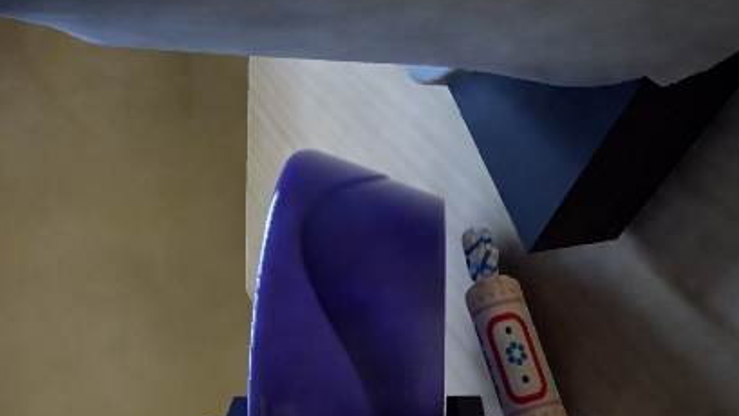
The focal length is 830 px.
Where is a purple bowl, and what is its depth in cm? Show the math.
Location: (326, 299)
Edges: (251, 343), (444, 345)
Size in pixels = √((444 - 251)² + (345 - 343)²) = 193 px
True size ≈ 3.7 cm
Depth = focal length × true size / size in pixels = 830 × 3.7 / 193 = 15.9 cm
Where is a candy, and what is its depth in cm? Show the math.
Location: (503, 324)
Edges: (489, 373), (543, 353)
Size in pixels = √((543 - 489)² + (373 - 353)²) = 58 px
True size ≈ 1.4 cm
Depth = focal length × true size / size in pixels = 830 × 1.4 / 58 = 20.0 cm
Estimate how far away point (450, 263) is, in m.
0.246
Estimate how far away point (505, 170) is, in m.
0.165
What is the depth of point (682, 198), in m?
0.153
